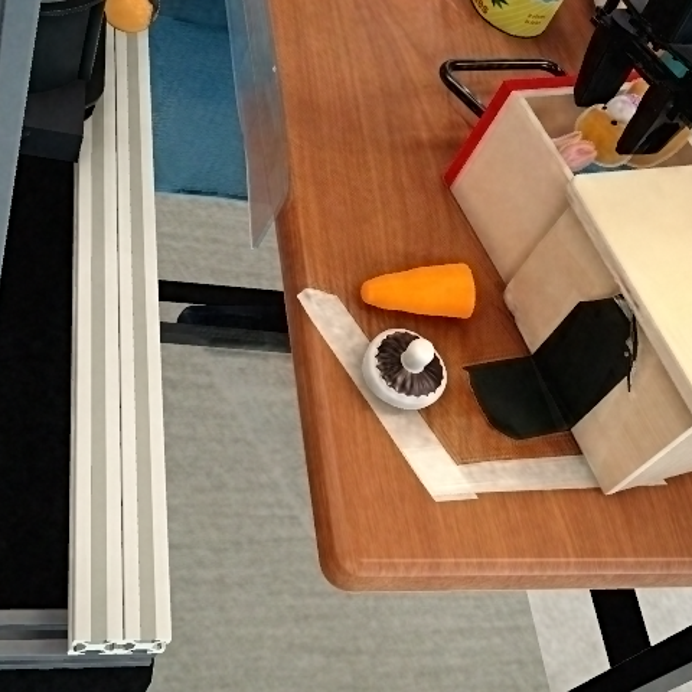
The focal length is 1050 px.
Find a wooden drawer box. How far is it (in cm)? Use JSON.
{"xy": [658, 353], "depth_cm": 50.9}
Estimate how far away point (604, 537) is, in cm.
55.8
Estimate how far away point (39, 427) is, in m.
0.496
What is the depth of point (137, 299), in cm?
50.6
